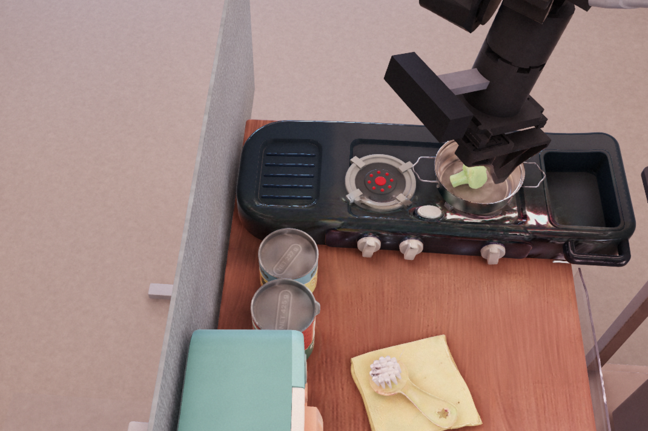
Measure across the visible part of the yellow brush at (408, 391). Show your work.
Actual size: about 10.0 cm
Endpoints: (370, 364), (454, 423)
Size in pixels = sqrt((454 - 370)^2 + (423 - 364)^2) = 103 px
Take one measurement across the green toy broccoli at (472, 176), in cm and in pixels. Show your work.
Actual size: about 3.7 cm
Endpoints: (453, 175), (486, 177)
Size in pixels = sqrt((486 - 453)^2 + (177 - 175)^2) = 33 px
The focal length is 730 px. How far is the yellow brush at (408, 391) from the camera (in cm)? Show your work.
Distance from the camera = focal length * actual size / size in pixels = 730 * 10.0 / 103 = 70.9 cm
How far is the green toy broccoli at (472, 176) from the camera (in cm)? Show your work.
Distance from the camera = focal length * actual size / size in pixels = 730 * 3.7 / 33 = 81.8 cm
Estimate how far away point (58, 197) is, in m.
1.815
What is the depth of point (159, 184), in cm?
182.7
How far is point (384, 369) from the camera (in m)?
0.735
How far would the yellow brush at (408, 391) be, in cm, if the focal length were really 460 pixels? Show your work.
Distance from the camera = focal length * actual size / size in pixels = 460 * 10.0 / 103 = 44.7 cm
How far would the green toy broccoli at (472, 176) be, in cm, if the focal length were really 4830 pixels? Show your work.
Distance from the camera = focal length * actual size / size in pixels = 4830 * 3.7 / 33 = 541.5 cm
